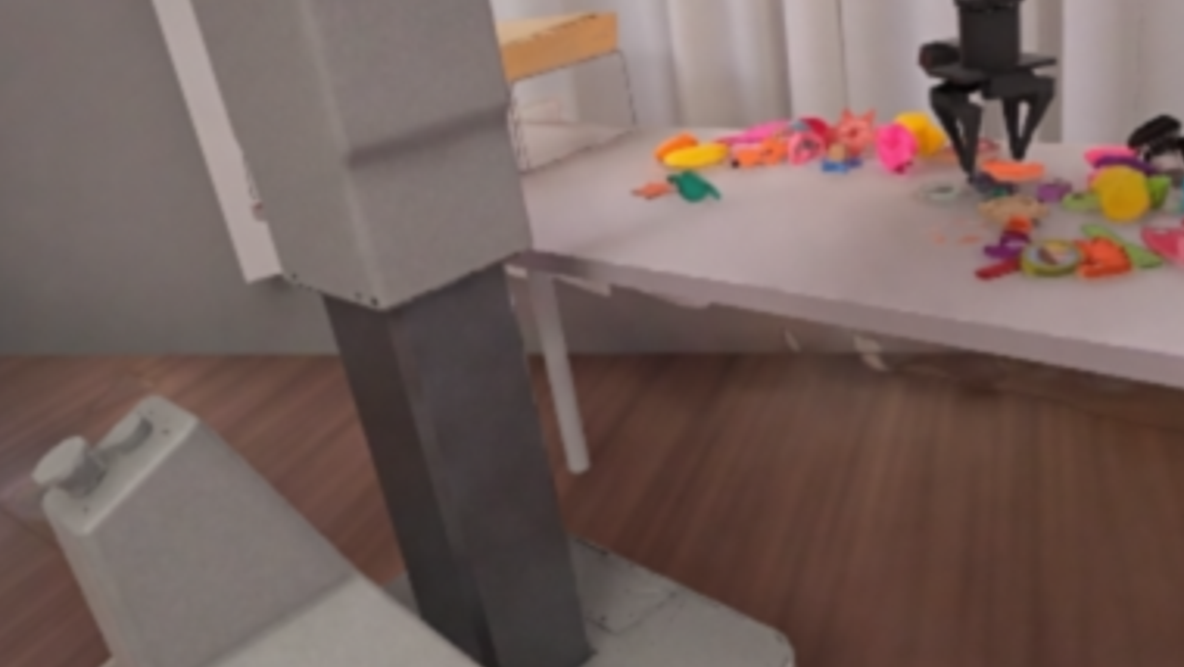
> Looking at the clear box at (565,101), how wide is it?
Approximately 0.4 feet.
> How far is the clear box at (565,101) from where the picture was taken?
Around 4.4 feet.
